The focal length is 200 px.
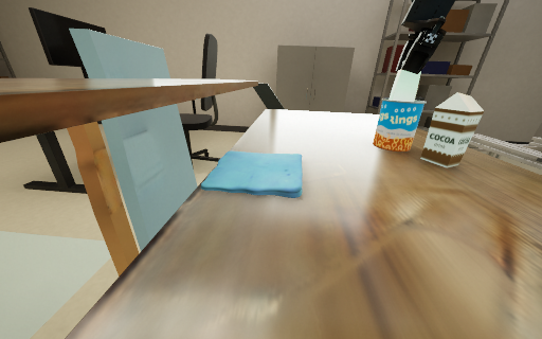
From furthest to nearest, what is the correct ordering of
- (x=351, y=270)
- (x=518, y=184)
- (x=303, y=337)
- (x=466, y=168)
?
(x=466, y=168)
(x=518, y=184)
(x=351, y=270)
(x=303, y=337)

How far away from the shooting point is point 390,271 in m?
0.126

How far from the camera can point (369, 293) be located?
0.113 metres

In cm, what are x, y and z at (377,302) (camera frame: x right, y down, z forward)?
(5.7, 7.2, 10.8)

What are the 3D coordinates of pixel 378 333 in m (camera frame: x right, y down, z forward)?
(0.051, 0.077, 0.095)

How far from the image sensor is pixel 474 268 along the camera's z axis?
13.1cm

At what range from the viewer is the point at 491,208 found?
19.8 centimetres

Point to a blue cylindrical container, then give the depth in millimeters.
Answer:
(387, 130), 345 millimeters

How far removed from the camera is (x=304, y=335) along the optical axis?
93mm

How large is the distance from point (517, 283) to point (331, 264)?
11.1cm

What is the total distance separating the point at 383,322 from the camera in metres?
0.099

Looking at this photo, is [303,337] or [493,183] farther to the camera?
[493,183]

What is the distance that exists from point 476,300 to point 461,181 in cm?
19.3

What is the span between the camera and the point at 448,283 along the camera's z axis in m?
0.120

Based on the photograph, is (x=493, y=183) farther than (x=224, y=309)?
Yes

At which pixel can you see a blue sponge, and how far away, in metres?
(288, 166), 0.245 metres

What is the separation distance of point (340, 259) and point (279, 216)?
0.058m

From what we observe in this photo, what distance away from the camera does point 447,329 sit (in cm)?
9.7

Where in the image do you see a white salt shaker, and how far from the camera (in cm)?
(405, 83), 32.5 cm

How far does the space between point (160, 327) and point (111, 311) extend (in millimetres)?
28
